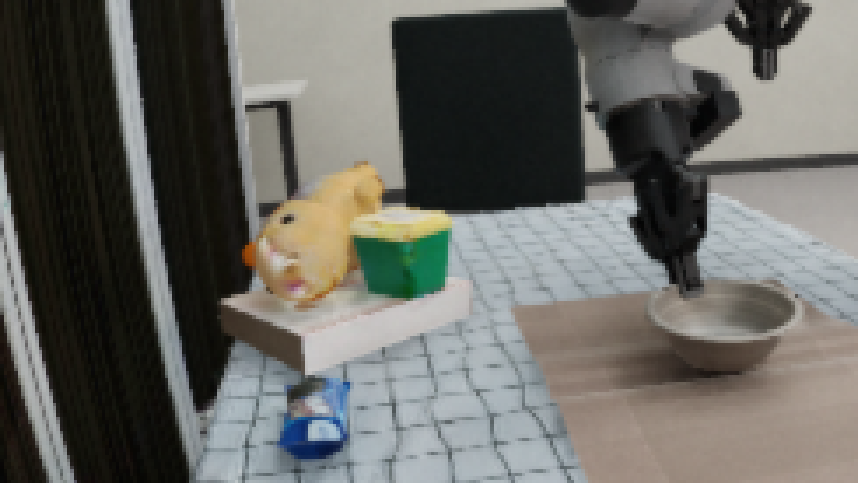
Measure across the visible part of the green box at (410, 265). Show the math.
Physical size ≈ 8.6 cm
Edge pixels: (361, 269), (447, 263)
Apparent size = √((447 − 361)² + (269 − 263)²) = 86 px
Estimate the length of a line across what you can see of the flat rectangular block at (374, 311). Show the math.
Physical size ≈ 23.7 cm
Edge pixels: (242, 340), (472, 291)
Apparent size = √((472 − 242)² + (340 − 291)²) = 235 px
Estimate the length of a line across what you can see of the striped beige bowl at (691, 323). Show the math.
Physical size ≈ 11.5 cm
Edge pixels: (654, 323), (798, 323)
Apparent size = 798 − 654 = 144 px
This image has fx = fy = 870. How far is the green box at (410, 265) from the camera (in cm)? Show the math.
Distance from the camera = focal length × physical size ÷ apparent size = 870 × 8.6 ÷ 86 = 87.0 cm
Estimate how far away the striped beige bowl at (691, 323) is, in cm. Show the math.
Distance from the camera = focal length × physical size ÷ apparent size = 870 × 11.5 ÷ 144 = 69.5 cm
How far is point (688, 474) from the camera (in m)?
0.568
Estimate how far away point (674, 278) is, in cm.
75.9
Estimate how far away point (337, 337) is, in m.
0.788
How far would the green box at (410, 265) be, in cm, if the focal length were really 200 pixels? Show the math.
Distance from the camera = focal length × physical size ÷ apparent size = 200 × 8.6 ÷ 86 = 20.0 cm
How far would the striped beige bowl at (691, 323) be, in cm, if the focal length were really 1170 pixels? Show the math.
Distance from the camera = focal length × physical size ÷ apparent size = 1170 × 11.5 ÷ 144 = 93.4 cm
